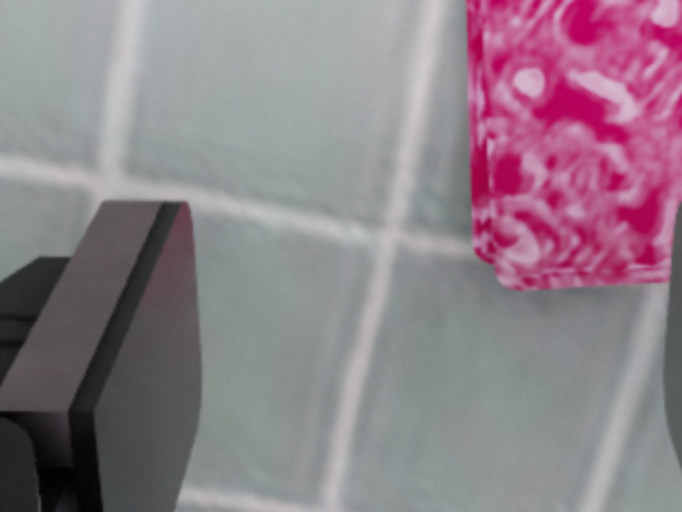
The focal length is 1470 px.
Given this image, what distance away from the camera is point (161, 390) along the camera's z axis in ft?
0.375

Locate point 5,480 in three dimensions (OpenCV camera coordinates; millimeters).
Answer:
(-19, 12, 84)

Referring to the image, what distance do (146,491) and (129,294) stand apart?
0.048ft

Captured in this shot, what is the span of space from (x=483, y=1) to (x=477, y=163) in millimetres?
23

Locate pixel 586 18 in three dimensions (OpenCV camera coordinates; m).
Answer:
(0.031, -0.030, 0.182)

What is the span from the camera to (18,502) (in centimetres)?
8.2

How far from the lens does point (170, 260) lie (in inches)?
4.61

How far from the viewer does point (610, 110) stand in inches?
7.35

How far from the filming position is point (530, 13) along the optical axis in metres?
0.182

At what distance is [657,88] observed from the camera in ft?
0.607

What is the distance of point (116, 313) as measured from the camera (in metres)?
0.104

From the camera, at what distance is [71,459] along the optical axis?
9.4 centimetres

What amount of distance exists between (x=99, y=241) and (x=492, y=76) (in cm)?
8.3

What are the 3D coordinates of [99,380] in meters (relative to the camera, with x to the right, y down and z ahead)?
(-0.015, 0.008, 0.096)

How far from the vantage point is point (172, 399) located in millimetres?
119
